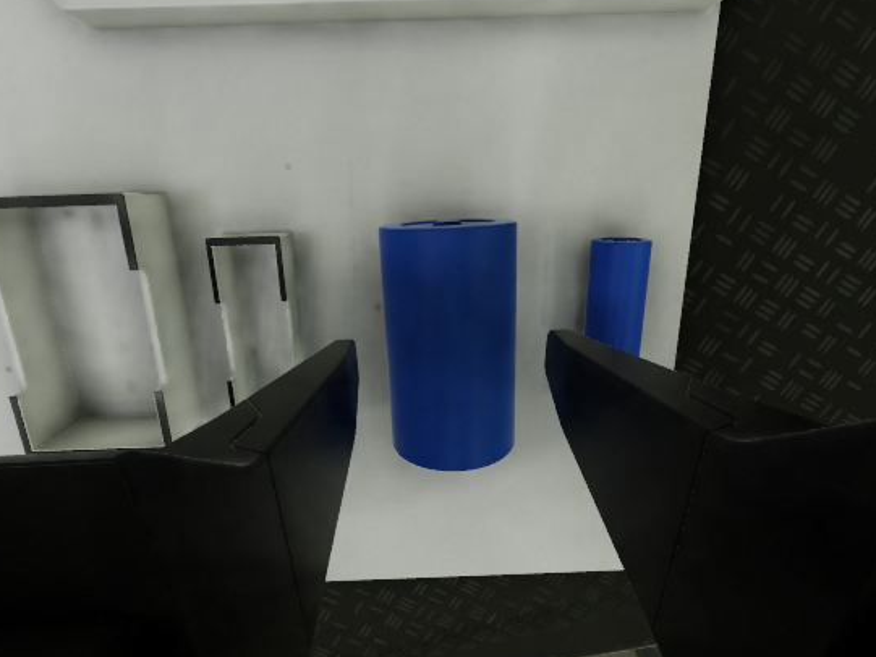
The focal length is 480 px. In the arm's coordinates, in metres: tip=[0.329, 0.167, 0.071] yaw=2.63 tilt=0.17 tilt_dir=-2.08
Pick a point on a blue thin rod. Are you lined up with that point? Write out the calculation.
Blue thin rod: at (625, 272)
Where the gripper would land: (442, 321)
Gap right in the image ≈ 0.045 m
Gap up in the image ≈ 0.013 m
Image right, in the arm's axes = (cos(yaw), sin(yaw)) = (cos(2.63), sin(2.63)) = (-0.872, 0.490)
Image up, in the arm's axes = (-sin(yaw), cos(yaw)) = (-0.490, -0.872)
Move = gap right × image right + gap up × image up = 0.045 × (-0.872, 0.490) + 0.013 × (-0.490, -0.872) = (-0.046, 0.011) m
Goal = tip + move = (0.329, 0.167) + (-0.046, 0.011) = (0.283, 0.178) m
Distance to move = √((-0.046)² + 0.011²) = 0.047 m
Lined up (within 0.02 m)? 0.047 ≥ 0.02, so no
